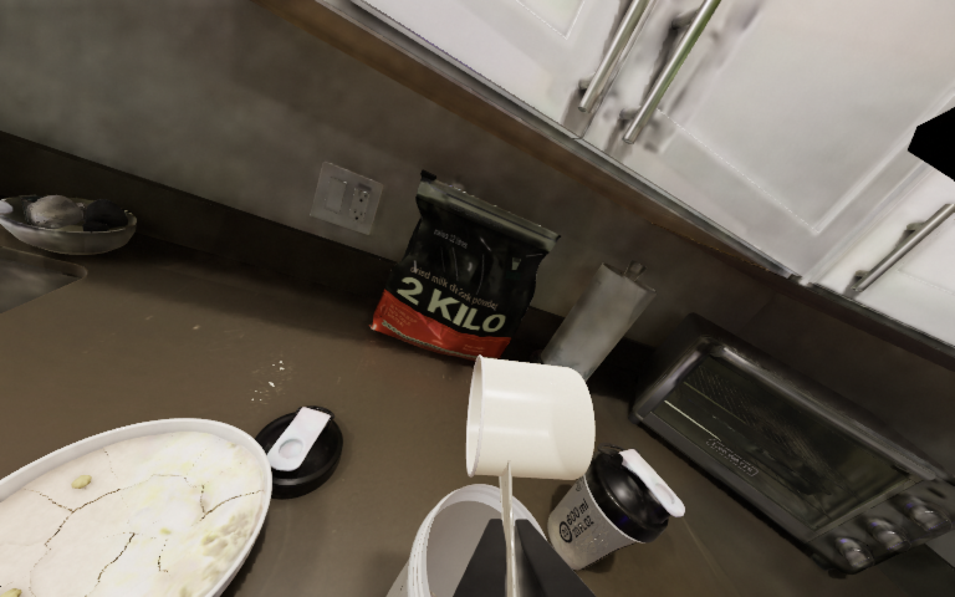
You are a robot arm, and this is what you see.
**In the wrist camera image, does the gripper need to move up or down to point straight at the creamy white food seen at 45,576?**
down

**Measure the gap from the fingertips to the black bottle lid seen at 296,448.**
30.6 cm

**Please say if the creamy white food seen at 45,576 is on the left or right of the tool.**
left

